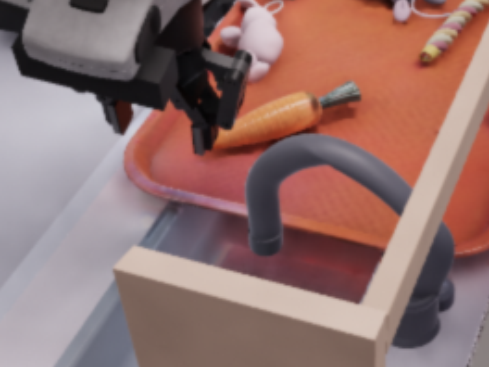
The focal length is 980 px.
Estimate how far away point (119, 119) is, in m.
0.711
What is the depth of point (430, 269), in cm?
58.6
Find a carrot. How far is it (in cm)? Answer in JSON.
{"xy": [278, 119], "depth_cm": 76.8}
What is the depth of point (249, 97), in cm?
83.2
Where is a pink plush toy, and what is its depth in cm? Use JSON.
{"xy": [254, 41], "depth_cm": 84.9}
